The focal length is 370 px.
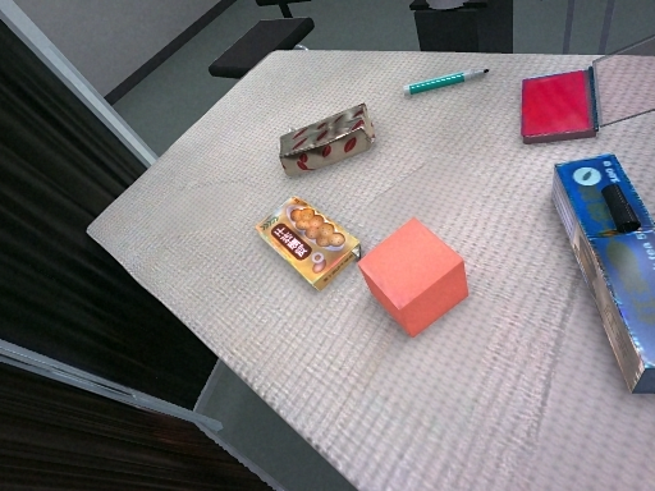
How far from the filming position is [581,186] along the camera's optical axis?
1.135 feet

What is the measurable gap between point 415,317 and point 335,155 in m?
0.306

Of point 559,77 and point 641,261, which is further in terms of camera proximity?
point 559,77

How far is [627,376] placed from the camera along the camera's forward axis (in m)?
0.283

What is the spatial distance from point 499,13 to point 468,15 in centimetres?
9.5

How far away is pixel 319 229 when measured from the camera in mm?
475

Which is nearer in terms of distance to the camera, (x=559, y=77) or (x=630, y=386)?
(x=630, y=386)

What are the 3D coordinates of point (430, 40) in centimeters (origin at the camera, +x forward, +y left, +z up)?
(80.1, -22.3, 44.4)

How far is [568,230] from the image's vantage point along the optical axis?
1.201 feet

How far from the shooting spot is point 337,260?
434 mm

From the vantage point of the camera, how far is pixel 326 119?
23.25 inches

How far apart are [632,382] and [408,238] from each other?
20.2 centimetres

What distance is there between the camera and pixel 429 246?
0.346 meters

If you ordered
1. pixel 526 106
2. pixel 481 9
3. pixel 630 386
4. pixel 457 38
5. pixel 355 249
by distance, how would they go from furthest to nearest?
1. pixel 457 38
2. pixel 481 9
3. pixel 526 106
4. pixel 355 249
5. pixel 630 386

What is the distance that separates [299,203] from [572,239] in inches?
12.72

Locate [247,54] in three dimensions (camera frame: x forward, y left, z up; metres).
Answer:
(1.525, 0.329, 0.787)

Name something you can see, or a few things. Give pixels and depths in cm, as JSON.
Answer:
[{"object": "foil snack package", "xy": [298, 156], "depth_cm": 56.6}, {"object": "salmon pink cube", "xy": [434, 281], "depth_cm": 32.4}, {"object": "teal marker", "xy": [441, 81], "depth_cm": 57.8}, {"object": "yellow snack box", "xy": [311, 229], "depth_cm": 48.0}, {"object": "black marker cap", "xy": [618, 198], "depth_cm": 31.2}]

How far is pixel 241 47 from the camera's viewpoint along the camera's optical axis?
1.595 meters
